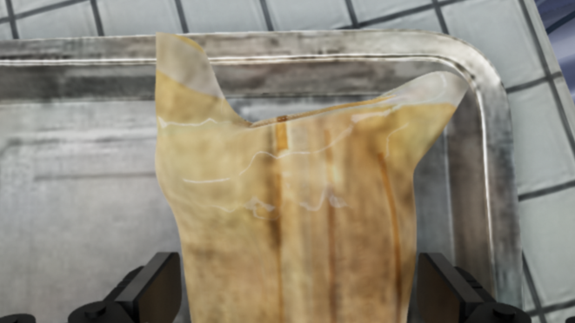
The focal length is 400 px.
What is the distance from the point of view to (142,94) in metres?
0.177

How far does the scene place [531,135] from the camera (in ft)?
0.583

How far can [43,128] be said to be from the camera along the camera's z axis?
0.179 metres

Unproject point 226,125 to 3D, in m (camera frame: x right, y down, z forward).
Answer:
(-0.019, -0.011, 0.123)

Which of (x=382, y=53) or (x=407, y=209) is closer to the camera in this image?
(x=407, y=209)

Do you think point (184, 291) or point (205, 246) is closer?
point (205, 246)

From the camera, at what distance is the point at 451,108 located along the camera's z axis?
0.122 m

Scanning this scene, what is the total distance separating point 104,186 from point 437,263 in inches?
5.40

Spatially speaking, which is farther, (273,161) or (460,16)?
(460,16)

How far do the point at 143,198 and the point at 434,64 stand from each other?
0.135m

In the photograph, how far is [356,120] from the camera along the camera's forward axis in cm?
11.9

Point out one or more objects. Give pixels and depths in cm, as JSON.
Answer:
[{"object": "wrapped bread pack", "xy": [333, 218], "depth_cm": 11.5}]

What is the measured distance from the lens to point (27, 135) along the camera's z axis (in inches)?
7.04

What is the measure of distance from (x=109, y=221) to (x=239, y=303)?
80 mm

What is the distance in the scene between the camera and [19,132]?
17.9 centimetres

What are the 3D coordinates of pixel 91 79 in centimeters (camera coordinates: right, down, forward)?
(-8.3, -3.5, 17.2)

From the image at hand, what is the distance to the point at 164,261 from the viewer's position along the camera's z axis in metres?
0.134
